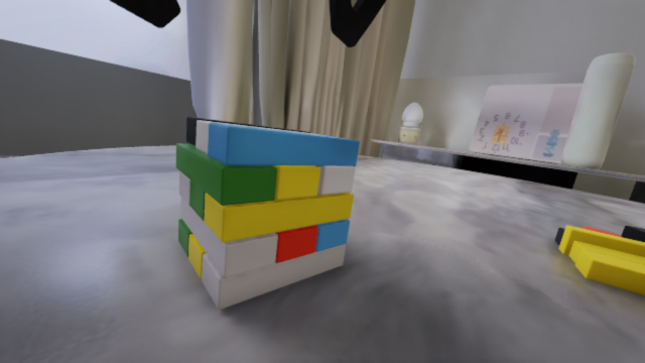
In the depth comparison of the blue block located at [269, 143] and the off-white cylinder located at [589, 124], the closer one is the blue block.
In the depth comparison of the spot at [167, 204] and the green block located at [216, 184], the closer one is the green block located at [216, 184].
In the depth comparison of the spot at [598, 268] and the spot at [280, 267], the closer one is the spot at [280, 267].
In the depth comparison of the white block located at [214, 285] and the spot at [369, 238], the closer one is the white block located at [214, 285].
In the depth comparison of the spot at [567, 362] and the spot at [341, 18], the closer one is the spot at [567, 362].
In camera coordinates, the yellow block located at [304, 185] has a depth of 0.081 m.
